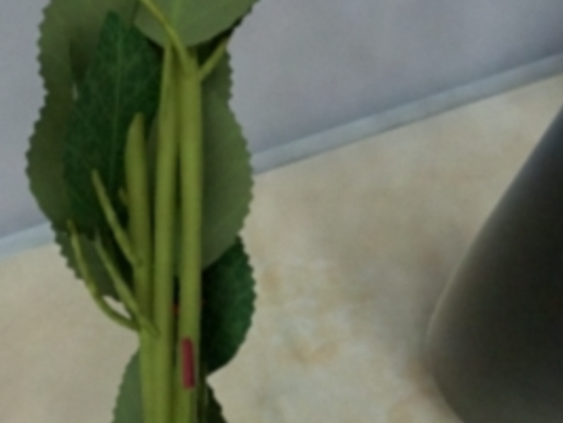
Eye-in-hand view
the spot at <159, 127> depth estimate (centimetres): 11
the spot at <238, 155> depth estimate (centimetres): 12
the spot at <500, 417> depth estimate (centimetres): 29
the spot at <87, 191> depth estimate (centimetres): 10
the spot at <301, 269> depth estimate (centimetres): 38
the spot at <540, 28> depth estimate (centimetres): 44
